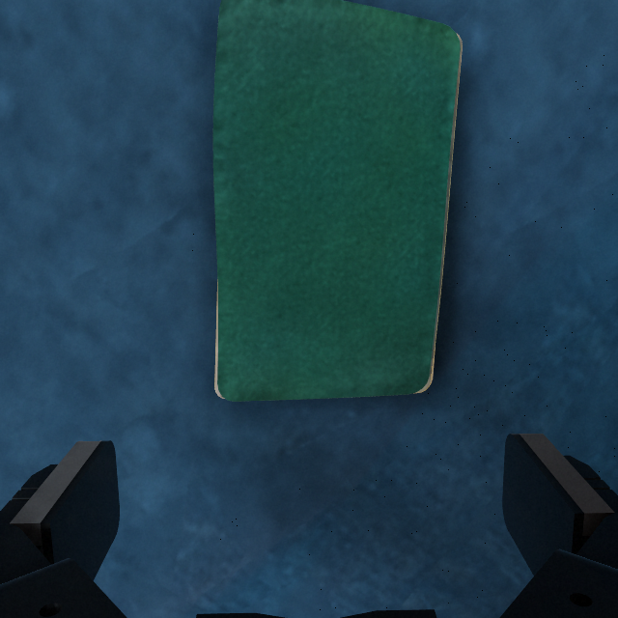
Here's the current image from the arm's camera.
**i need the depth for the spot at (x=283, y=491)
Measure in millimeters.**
About 244 millimeters from the camera.

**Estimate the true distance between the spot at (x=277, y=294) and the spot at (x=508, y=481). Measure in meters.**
Close to 0.086 meters.

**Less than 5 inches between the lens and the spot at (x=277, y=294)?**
Nope.

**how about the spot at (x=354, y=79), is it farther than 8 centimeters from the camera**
Yep.

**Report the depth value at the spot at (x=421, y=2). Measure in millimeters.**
Its depth is about 210 millimeters.

